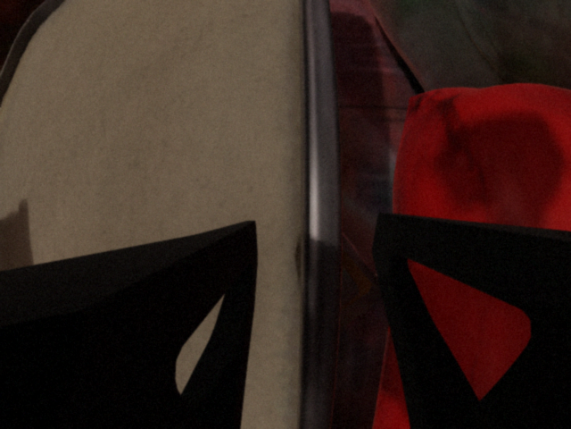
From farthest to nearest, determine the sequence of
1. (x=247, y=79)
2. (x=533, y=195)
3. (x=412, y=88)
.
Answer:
(x=412, y=88)
(x=247, y=79)
(x=533, y=195)

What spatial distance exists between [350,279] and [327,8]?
137 mm

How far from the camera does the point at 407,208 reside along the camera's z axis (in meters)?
0.109

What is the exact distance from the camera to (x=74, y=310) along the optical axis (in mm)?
12

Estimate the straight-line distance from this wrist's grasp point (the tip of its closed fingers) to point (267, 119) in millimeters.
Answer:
67

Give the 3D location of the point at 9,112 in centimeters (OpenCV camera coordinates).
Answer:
(-31.2, -11.5, 17.2)

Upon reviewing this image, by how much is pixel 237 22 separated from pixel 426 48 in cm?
15.2

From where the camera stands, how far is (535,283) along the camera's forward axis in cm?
2.2

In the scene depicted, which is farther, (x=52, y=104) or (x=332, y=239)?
(x=52, y=104)

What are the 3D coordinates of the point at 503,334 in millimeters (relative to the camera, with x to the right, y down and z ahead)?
(74, 41, 64)

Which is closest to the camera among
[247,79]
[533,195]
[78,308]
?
[78,308]

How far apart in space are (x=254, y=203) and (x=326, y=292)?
52mm

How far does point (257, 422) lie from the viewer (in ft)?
0.372

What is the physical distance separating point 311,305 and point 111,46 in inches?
8.66

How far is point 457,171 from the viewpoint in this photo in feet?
0.265

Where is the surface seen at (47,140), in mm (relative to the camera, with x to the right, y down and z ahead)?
(-191, -59, 151)

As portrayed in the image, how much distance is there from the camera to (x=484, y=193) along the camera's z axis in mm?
72

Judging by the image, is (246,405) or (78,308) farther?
(246,405)

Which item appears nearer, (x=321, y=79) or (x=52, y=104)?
(x=321, y=79)

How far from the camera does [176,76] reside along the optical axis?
5.16 inches

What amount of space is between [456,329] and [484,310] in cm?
1.4

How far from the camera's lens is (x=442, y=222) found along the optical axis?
4.4 cm

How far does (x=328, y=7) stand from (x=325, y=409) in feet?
0.569

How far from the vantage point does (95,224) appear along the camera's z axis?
13.4 cm

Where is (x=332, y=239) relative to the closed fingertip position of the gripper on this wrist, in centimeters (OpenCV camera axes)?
(0.6, 0.1, 0.8)

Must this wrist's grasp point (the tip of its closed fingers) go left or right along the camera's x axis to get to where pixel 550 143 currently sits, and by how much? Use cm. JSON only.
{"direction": "right", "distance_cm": 8.1}

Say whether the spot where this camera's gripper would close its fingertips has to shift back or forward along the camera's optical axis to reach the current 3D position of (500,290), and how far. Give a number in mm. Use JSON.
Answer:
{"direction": "back", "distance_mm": 54}
